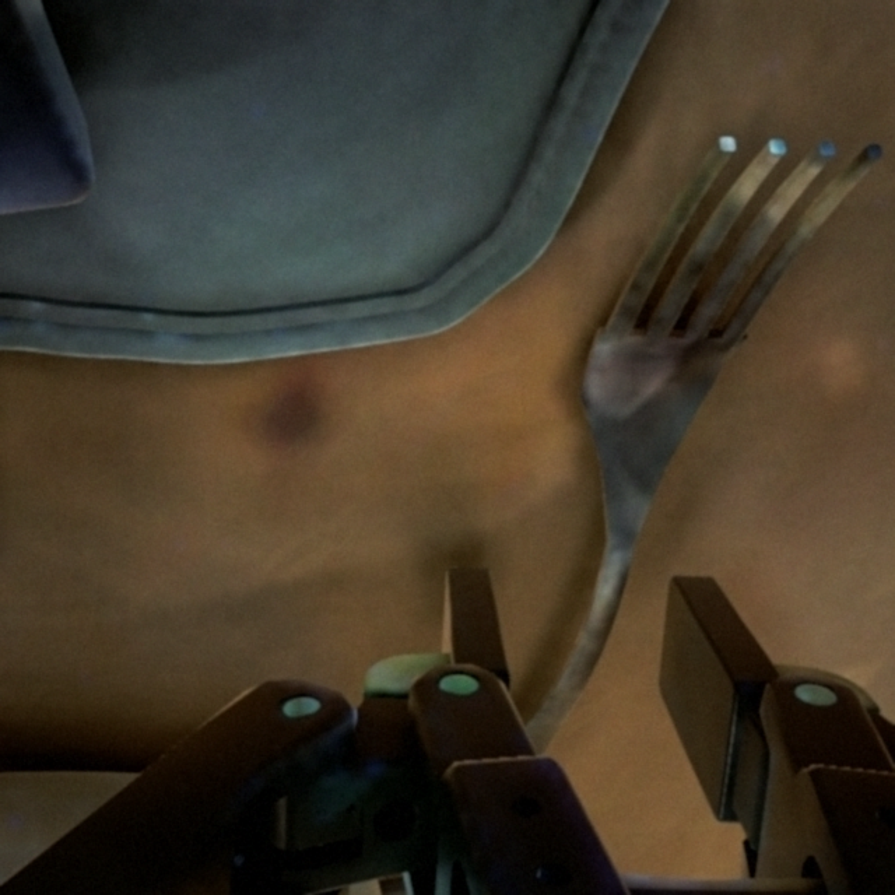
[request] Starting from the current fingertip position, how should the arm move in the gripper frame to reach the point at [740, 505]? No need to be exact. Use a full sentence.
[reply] Expressed in the hand's own frame, the displacement to the point at [740, 505] is 3 cm right, 2 cm up and 1 cm forward.
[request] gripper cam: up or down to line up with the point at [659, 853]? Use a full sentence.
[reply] Judging by the wrist camera, the tool tip reaches alignment with the point at [659, 853] by moving down.
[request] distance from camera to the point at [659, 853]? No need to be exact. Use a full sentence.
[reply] Seen from the camera, the point at [659, 853] lies at a depth of 27 cm.
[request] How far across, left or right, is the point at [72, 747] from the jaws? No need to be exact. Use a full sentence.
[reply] Compared with the fingertips, the point at [72, 747] sits off to the side by 9 cm left.
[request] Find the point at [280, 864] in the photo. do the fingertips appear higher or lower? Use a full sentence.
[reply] The fingertips are higher in the photo.
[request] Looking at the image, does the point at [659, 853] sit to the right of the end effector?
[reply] Yes
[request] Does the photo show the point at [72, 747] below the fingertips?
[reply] Yes.
